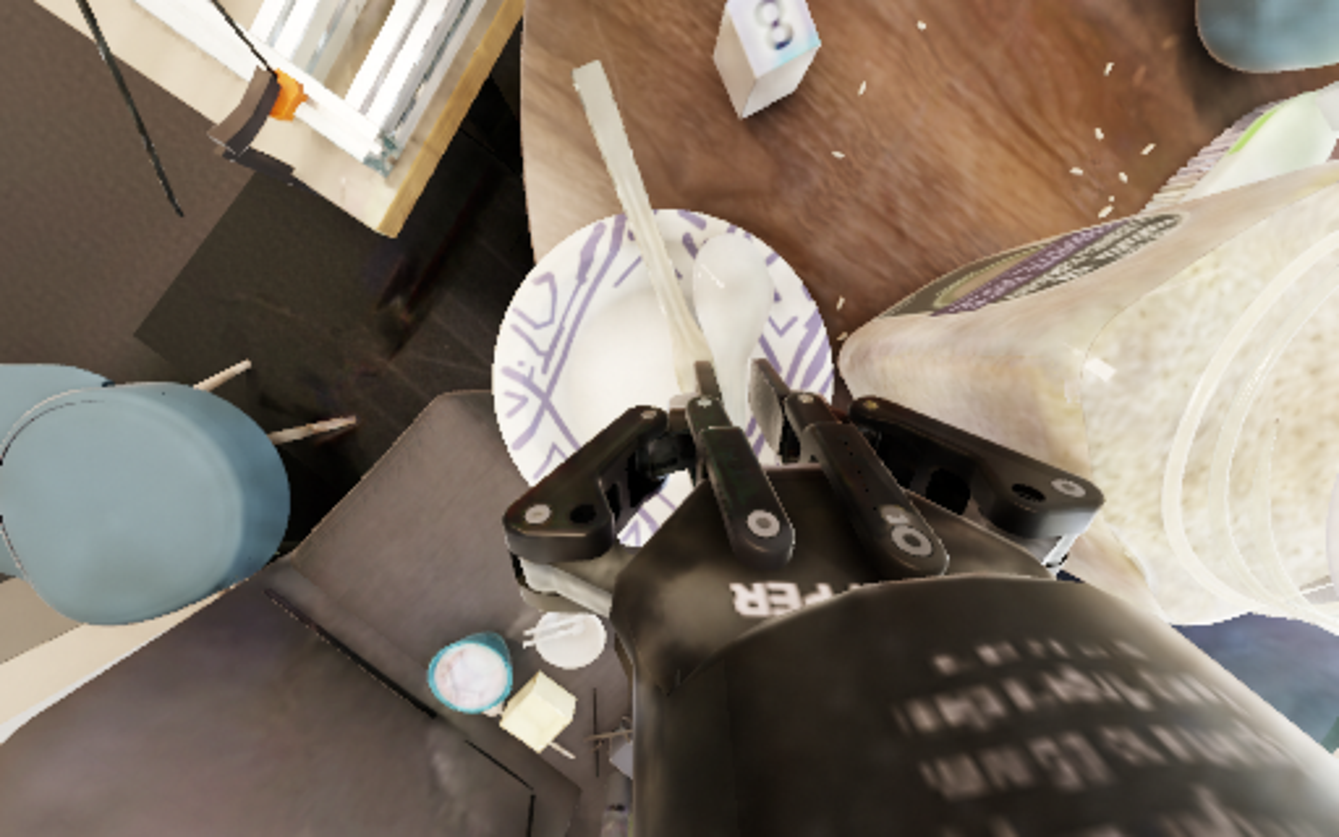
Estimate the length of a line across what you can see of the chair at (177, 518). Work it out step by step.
Actual span ≈ 49.6 cm
Edges: (176, 384), (179, 611)
Span in the image = sqrt((179 - 176)^2 + (611 - 384)^2) = 227 px
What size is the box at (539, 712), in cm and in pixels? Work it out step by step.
Actual span ≈ 14.2 cm
Edges: (518, 693), (559, 730)
Span in the image = sqrt((559 - 518)^2 + (730 - 693)^2) = 55 px
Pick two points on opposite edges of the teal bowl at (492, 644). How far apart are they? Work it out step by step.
Actual span ≈ 20.0 cm
Edges: (434, 694), (509, 657)
Span in the image = sqrt((509 - 434)^2 + (694 - 657)^2) = 84 px
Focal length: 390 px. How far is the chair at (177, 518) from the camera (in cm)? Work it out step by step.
Distance = focal length * actual span / span in the image = 390 * 49.6 / 227 = 85.2 cm
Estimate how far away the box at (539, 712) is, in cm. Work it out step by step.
Distance = focal length * actual span / span in the image = 390 * 14.2 / 55 = 100.7 cm
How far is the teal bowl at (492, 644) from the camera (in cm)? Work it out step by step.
Distance = focal length * actual span / span in the image = 390 * 20.0 / 84 = 92.9 cm
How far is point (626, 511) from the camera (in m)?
0.11
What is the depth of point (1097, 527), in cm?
10.4
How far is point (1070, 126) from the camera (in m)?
0.20
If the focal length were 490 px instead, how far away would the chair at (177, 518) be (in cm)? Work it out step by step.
Distance = focal length * actual span / span in the image = 490 * 49.6 / 227 = 107.1 cm
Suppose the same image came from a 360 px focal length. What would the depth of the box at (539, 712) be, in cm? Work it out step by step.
Distance = focal length * actual span / span in the image = 360 * 14.2 / 55 = 92.9 cm
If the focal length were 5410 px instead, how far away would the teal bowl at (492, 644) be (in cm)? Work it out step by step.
Distance = focal length * actual span / span in the image = 5410 * 20.0 / 84 = 1288.1 cm
